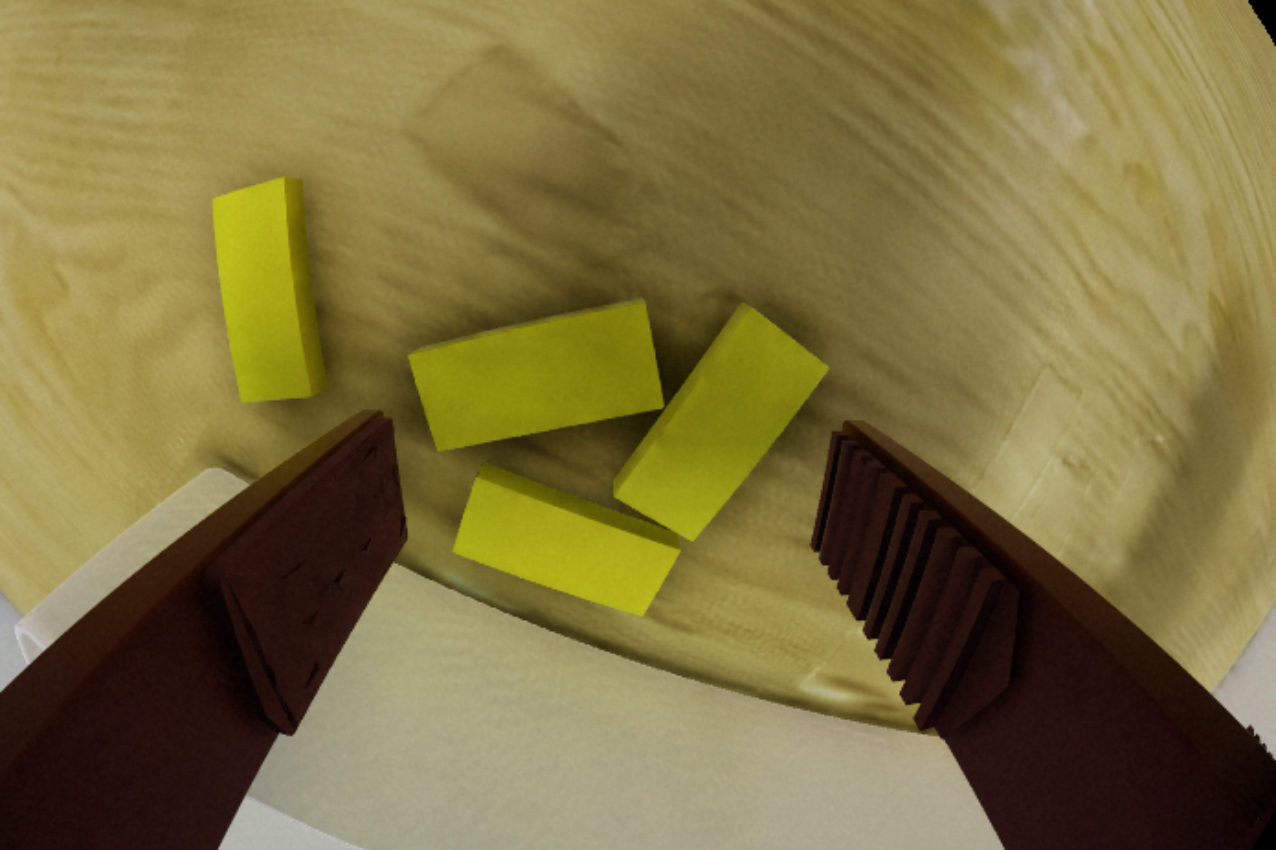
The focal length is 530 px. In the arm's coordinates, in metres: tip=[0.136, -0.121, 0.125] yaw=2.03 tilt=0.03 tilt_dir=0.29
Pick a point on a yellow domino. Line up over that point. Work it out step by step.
Yellow domino: at (592, 535)
Where the gripper would land: (612, 420)
Error right in the picture ≈ -0.003 m
Error up in the picture ≈ -0.023 m
Picture right, in the arm's axes = (cos(yaw), sin(yaw)) = (cos(2.03), sin(2.03)) = (-0.443, 0.896)
Picture up, in the arm's axes = (-sin(yaw), cos(yaw)) = (-0.896, -0.443)
Move = error right · picture right + error up · picture up = -0.003 · (-0.443, 0.896) + (-0.023) · (-0.896, -0.443) = (0.022, 0.008) m
New position = tip + move = (0.136, -0.121) + (0.022, 0.008) = (0.158, -0.113) m
Distance to move = √(0.022² + 0.008²) = 0.023 m
Lined up before moving (within 0.02 m)? 0.023 ≥ 0.02, so no
